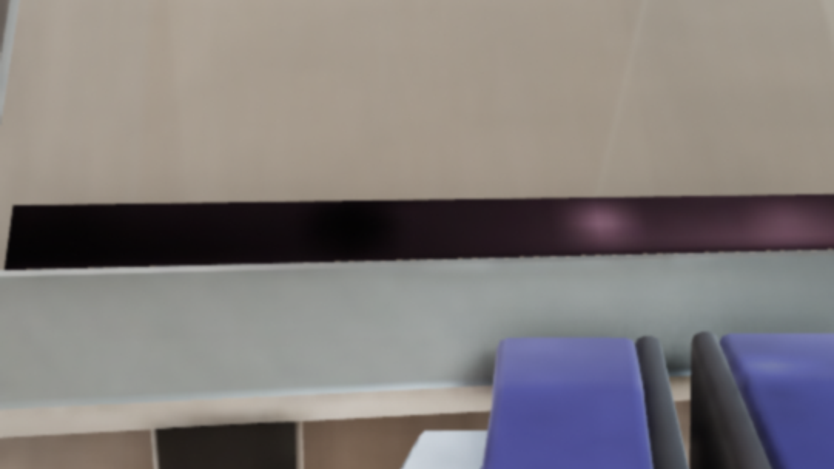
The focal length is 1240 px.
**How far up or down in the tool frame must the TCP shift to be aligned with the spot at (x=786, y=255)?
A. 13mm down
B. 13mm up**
B

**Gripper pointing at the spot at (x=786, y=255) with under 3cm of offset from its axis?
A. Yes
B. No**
A

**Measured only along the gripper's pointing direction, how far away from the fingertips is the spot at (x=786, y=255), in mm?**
14mm

